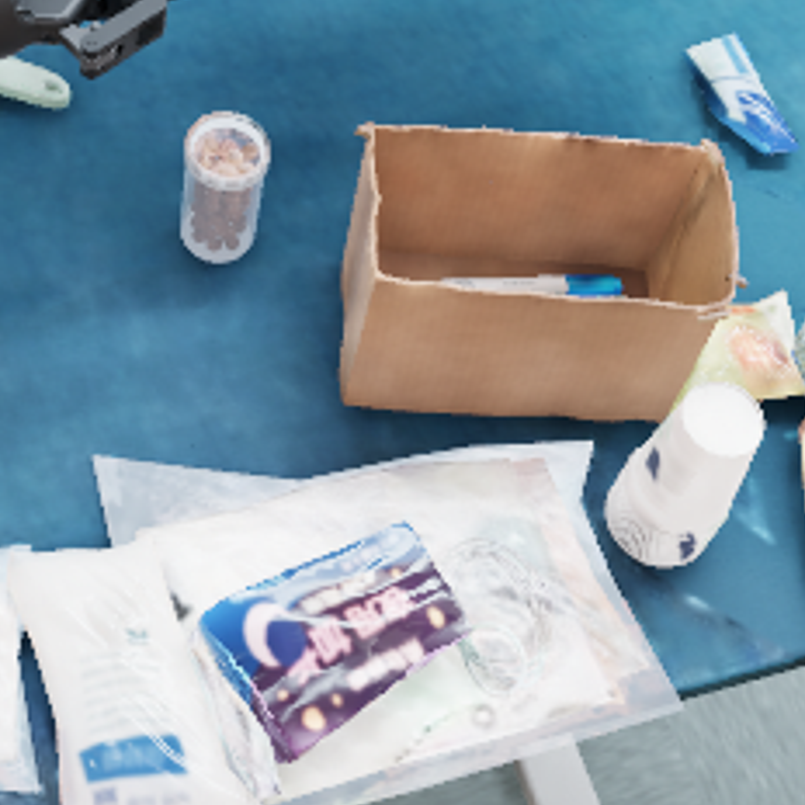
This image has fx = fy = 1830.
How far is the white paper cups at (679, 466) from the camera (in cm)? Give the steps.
Physical span ≈ 7.0 cm
Endpoints: (645, 441), (731, 505)
Apparent span = √((731 − 645)² + (505 − 441)²) = 107 px
Distance from the camera = focal length × physical span / apparent span = 1830 × 7.0 / 107 = 119.7 cm
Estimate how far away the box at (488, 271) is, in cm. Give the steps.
Physical span ≈ 26.8 cm
Endpoints: (344, 264), (745, 285)
Apparent span = √((745 − 344)² + (285 − 264)²) = 402 px
Distance from the camera = focal length × physical span / apparent span = 1830 × 26.8 / 402 = 122.0 cm
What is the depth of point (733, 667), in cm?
122.2
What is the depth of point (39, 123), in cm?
132.1
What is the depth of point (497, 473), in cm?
125.2
